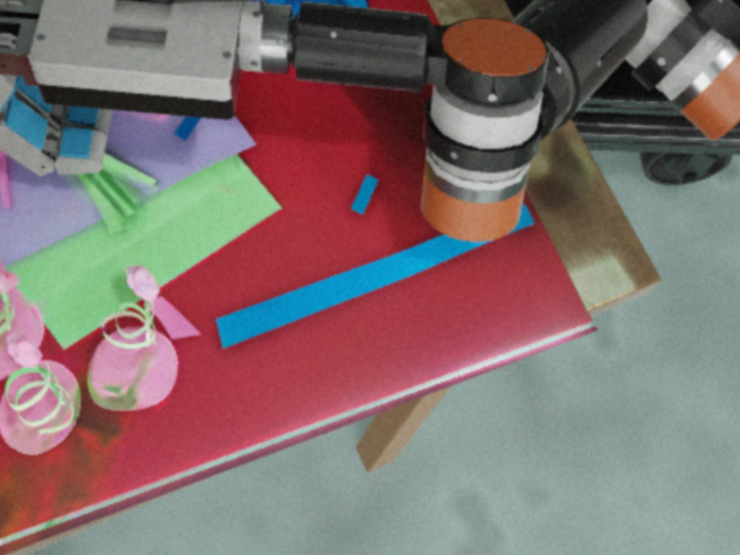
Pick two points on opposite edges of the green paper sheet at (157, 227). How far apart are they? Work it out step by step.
Actual span ≈ 18.2 cm
Opposite edges: (36, 306), (249, 169)
Apparent span = √((249 − 36)² + (306 − 169)²) = 253 px
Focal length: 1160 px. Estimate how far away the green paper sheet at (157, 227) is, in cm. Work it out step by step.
Depth = focal length × actual span ÷ apparent span = 1160 × 18.2 ÷ 253 = 83.4 cm
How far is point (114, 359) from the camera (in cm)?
78.9
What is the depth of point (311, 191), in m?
0.876
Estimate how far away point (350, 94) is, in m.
0.916
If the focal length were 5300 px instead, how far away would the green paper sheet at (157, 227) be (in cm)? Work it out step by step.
Depth = focal length × actual span ÷ apparent span = 5300 × 18.2 ÷ 253 = 381.3 cm
